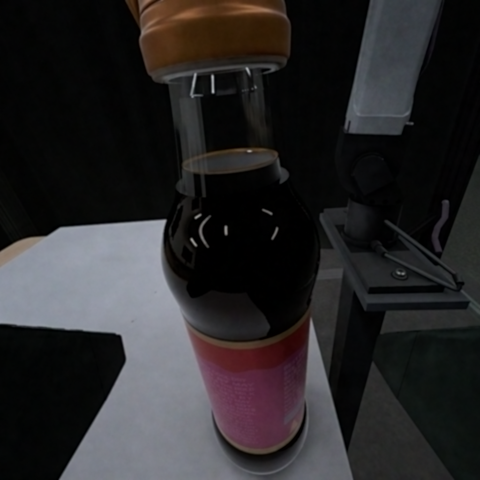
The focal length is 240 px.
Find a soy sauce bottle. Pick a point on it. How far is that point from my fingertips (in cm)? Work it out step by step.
Where the fingertips would meet: pixel (249, 328), depth ≈ 8.1 cm
Soy sauce bottle: pixel (253, 365), depth ≈ 9.6 cm
Forward = object depth - fingertip depth = 9.6 - 8.1 = 1.5 cm
Right of the fingertips ≈ 0.2 cm
Down from the fingertips ≈ 2.0 cm
Straight-line distance = √(forward² + right² + down²) = √(1.5² + 0.2² + 2.0²) = 2.5 cm
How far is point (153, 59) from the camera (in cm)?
6.0
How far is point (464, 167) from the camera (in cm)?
101.7
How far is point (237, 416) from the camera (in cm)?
11.8
